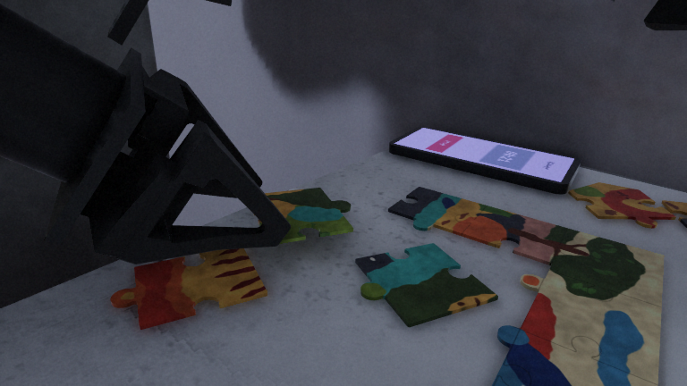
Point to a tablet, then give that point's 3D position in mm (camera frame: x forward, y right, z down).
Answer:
(551,179), at (368, 170, -11)

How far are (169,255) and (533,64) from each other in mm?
377

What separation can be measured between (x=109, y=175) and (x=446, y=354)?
6.96 inches

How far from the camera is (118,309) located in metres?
0.222

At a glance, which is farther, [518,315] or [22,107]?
[518,315]

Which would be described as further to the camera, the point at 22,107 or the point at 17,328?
the point at 17,328

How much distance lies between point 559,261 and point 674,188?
0.195 m

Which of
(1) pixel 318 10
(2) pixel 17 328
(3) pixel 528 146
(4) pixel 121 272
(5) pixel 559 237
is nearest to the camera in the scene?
(2) pixel 17 328

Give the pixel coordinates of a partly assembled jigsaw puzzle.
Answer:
[544,237]

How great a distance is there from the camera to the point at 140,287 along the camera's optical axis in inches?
9.23

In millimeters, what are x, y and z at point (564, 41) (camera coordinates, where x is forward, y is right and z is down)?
(407, 201, -137)

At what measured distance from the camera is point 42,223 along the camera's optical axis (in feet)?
1.208

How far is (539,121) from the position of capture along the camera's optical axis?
0.443m

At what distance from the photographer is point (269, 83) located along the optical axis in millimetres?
683

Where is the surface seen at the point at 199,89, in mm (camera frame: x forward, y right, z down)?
(812, -261, -187)

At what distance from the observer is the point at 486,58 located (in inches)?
18.05

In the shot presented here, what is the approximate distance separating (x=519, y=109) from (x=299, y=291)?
32.3cm

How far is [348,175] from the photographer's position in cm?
38.6

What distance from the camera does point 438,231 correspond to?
0.303 meters
